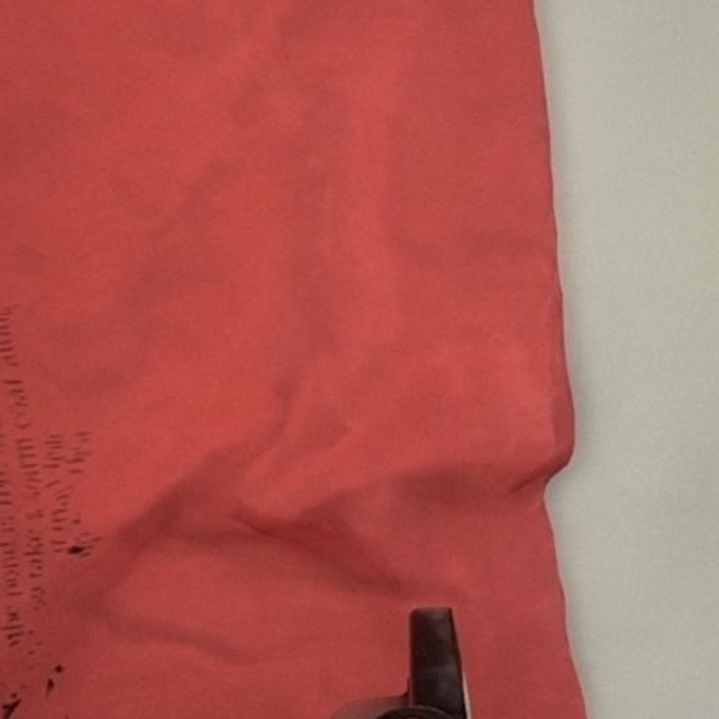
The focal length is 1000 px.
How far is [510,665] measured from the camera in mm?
307

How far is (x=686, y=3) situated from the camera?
0.29m

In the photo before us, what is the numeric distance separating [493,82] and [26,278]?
0.14 metres

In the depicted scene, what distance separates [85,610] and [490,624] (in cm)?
12.5

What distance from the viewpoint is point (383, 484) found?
29.6cm

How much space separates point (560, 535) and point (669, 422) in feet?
0.16

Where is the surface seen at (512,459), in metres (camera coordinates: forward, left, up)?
(0.297, -0.046, -0.030)

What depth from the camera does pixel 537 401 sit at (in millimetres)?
296

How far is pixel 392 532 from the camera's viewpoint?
0.30 meters

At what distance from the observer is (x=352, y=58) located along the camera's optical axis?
0.946 ft

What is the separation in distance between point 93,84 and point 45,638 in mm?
162

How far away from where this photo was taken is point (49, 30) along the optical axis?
0.28 meters

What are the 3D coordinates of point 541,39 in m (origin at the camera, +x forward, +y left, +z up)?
(0.294, -0.051, 0.088)

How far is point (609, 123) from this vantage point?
0.974 ft

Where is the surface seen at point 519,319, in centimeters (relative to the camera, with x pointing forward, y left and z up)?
(29.6, -4.7, 1.1)

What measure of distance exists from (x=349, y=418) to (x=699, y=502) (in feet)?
0.37

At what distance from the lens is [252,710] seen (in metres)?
0.31

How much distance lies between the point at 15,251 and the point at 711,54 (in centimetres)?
20.4
